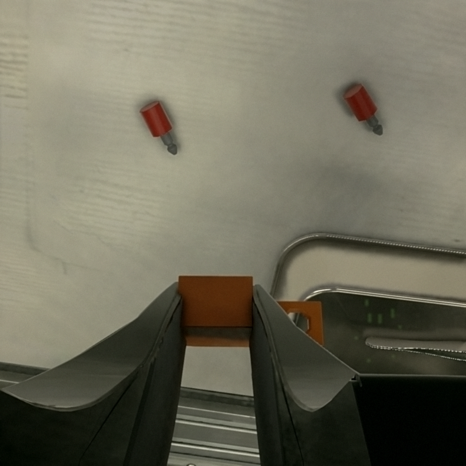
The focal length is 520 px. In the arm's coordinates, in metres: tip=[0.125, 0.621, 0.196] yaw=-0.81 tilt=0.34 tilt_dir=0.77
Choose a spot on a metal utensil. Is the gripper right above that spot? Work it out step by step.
Metal utensil: at (442, 347)
Going straight down, the gripper lands at: (229, 94)
Gap right in the image ≈ 0.131 m
Gap up in the image ≈ -0.142 m
Image right, in the arm's axes = (cos(yaw), sin(yaw)) = (cos(-0.81), sin(-0.81)) = (0.689, -0.724)
Image up, in the arm's axes = (-sin(yaw), cos(yaw)) = (0.724, 0.689)
Move = gap right · image right + gap up · image up = 0.131 · (0.689, -0.724) + (-0.142) · (0.724, 0.689) = (-0.013, -0.193) m
Target = tip + move = (0.125, 0.621) + (-0.013, -0.193) = (0.112, 0.428) m
Length of the move = √((-0.013)² + (-0.193)²) = 0.193 m
Lined up (within 0.02 m)? 0.193 ≥ 0.02, so no
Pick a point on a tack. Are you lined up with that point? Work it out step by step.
Tack: at (361, 102)
Going straight down, the gripper lands at: (229, 94)
Gap right in the image ≈ 0.071 m
Gap up in the image ≈ -0.001 m
Image right, in the arm's axes = (cos(yaw), sin(yaw)) = (cos(-0.81), sin(-0.81)) = (0.689, -0.724)
Image up, in the arm's axes = (-sin(yaw), cos(yaw)) = (0.724, 0.689)
Move = gap right · image right + gap up · image up = 0.071 · (0.689, -0.724) + (-0.001) · (0.724, 0.689) = (0.048, -0.052) m
Target = tip + move = (0.125, 0.621) + (0.048, -0.052) = (0.173, 0.569) m
Length of the move = √(0.048² + (-0.052)²) = 0.071 m
Lined up (within 0.02 m)? 0.071 ≥ 0.02, so no
